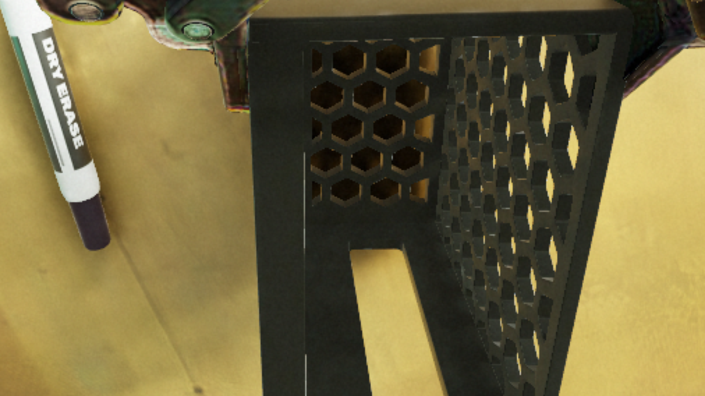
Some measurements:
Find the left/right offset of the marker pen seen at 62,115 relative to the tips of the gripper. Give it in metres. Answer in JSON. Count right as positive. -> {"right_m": -0.123}
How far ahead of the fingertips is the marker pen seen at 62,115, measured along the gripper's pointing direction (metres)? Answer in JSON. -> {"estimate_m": 0.096}
